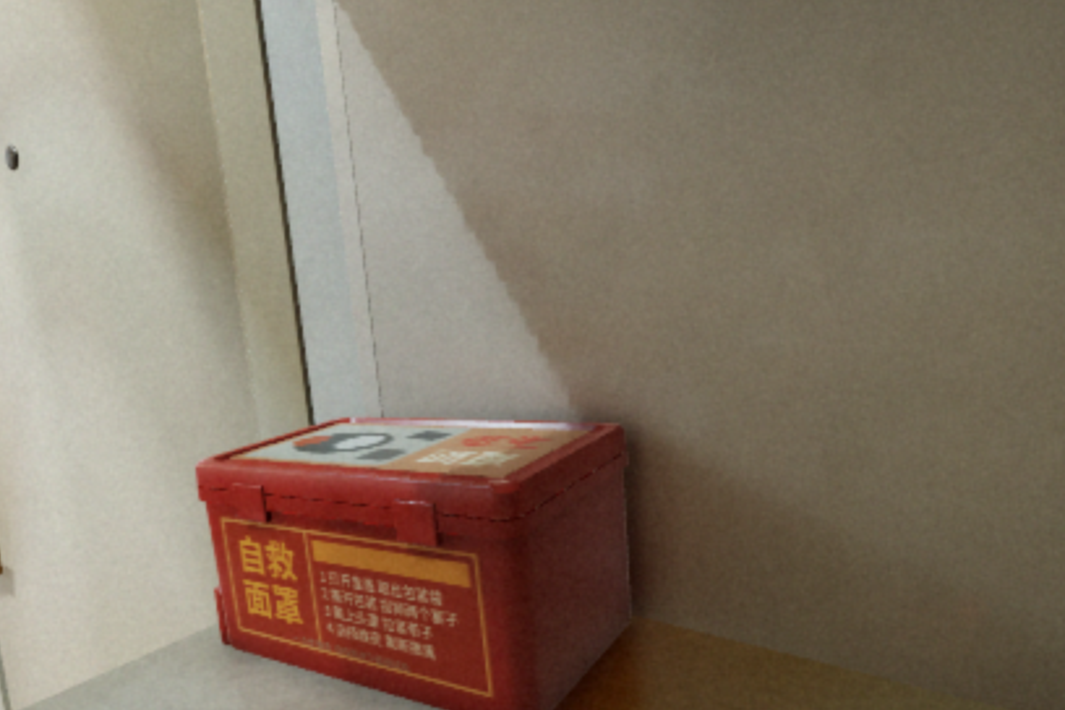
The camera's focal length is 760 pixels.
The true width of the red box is 21.1 centimetres.
